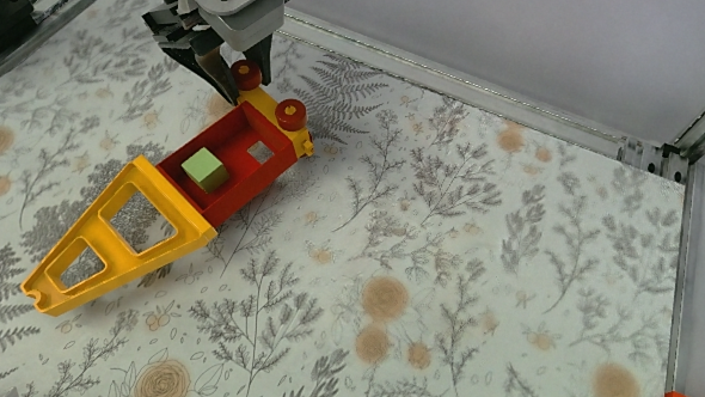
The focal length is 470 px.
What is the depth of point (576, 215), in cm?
46.7
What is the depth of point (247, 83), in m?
0.423
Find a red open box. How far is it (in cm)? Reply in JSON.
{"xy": [246, 173], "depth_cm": 43.1}
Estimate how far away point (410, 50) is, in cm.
64.0
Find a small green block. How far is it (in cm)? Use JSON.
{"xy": [210, 177], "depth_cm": 40.5}
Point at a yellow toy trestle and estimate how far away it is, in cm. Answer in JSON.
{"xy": [111, 240], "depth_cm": 37.1}
